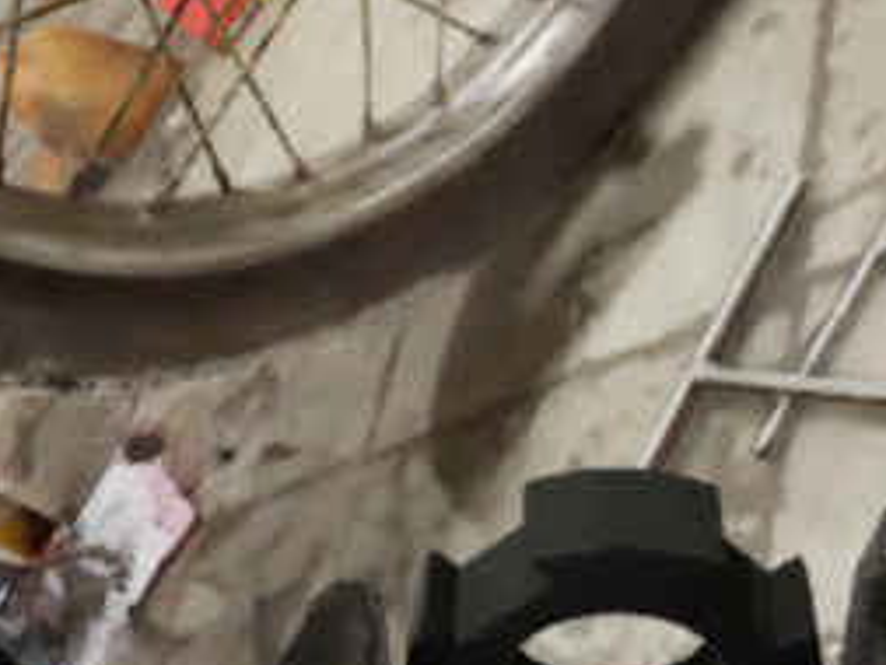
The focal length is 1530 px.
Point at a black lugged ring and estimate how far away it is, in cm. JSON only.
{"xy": [593, 568], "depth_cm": 8.4}
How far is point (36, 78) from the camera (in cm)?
132.5
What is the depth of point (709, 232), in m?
0.698
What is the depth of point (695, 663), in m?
0.099
